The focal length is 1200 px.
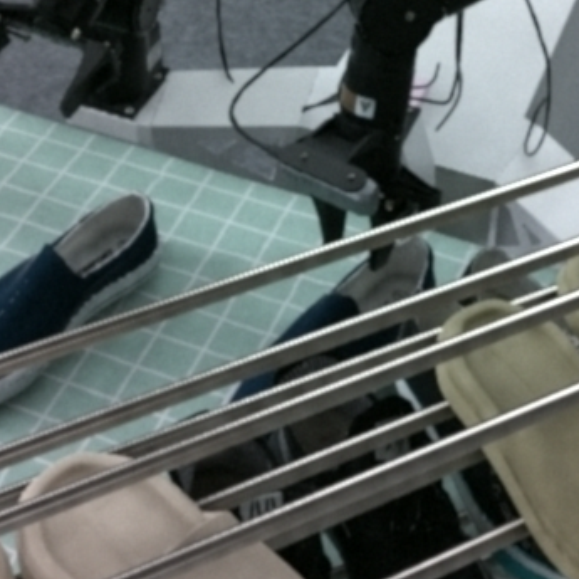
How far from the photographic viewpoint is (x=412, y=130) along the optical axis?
1.317 meters

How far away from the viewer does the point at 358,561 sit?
820mm

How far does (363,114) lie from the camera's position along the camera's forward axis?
3.143 feet

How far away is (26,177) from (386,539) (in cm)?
61.9

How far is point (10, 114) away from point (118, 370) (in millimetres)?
384

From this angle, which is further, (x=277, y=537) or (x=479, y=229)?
(x=479, y=229)

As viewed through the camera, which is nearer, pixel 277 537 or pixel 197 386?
pixel 197 386

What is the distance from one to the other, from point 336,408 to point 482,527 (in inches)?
5.41

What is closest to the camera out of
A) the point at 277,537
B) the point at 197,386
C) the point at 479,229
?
the point at 197,386

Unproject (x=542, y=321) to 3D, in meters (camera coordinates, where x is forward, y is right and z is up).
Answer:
(0.692, 0.145, -0.018)

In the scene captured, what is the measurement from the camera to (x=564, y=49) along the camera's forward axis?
1.667 meters

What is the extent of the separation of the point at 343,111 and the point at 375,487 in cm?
43.5

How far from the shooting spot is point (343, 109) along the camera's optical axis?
97.4 cm

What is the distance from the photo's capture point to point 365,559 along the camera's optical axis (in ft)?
2.676

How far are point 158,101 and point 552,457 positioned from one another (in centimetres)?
78.5

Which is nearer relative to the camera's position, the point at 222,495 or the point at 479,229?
the point at 222,495

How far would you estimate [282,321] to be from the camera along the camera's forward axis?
3.685 ft

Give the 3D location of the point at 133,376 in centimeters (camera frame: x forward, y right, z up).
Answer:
(107.9, -13.6, -7.5)

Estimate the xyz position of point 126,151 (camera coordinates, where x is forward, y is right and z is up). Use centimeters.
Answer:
(128.1, -17.3, 14.7)

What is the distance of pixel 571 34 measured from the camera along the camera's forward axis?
1.695 m

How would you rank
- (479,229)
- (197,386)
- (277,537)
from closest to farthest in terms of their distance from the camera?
(197,386) → (277,537) → (479,229)

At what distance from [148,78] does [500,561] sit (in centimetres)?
71.8

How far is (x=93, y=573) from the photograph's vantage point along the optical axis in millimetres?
684
